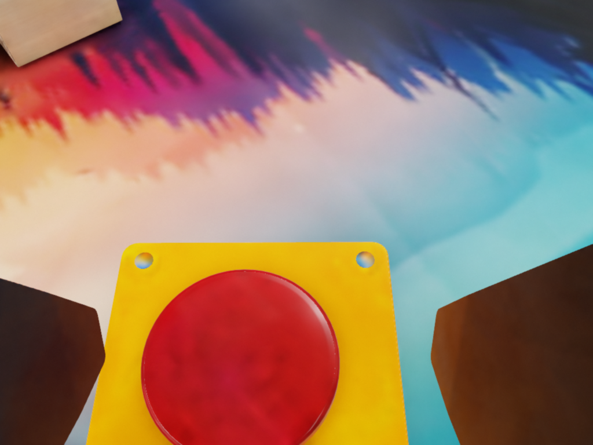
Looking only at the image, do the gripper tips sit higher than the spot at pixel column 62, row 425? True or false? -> True.
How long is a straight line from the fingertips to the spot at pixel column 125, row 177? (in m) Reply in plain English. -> Straight-line range from the fingertips to the spot at pixel column 125, row 177: 0.162 m.
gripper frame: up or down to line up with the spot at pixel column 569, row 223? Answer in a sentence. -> In the tool frame, the vertical direction toward the spot at pixel column 569, row 223 is down.
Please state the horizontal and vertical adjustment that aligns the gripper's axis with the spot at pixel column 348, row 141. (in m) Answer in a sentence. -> To line the gripper up with the spot at pixel column 348, row 141 in its own frame, it should move 0.029 m right and 0.016 m down.
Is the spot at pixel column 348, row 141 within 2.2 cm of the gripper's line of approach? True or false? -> false
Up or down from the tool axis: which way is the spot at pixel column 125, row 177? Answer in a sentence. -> In the gripper frame, pointing straight at the spot at pixel column 125, row 177 requires the gripper to move down.
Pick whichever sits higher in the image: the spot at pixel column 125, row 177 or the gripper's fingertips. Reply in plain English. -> In the image, the spot at pixel column 125, row 177 appears higher than the gripper's fingertips.
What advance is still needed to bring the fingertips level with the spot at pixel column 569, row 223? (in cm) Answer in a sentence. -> Along the tool axis, the spot at pixel column 569, row 223 sits beyond the tool tip by 12.1 cm.
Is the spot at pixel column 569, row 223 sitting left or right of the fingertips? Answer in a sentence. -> Horizontally, the spot at pixel column 569, row 223 is offset from the gripper to the right.
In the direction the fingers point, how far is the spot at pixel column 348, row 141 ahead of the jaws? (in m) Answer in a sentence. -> Along the gripper's pointing direction, the spot at pixel column 348, row 141 lies ahead of the fingertips by 0.160 m.
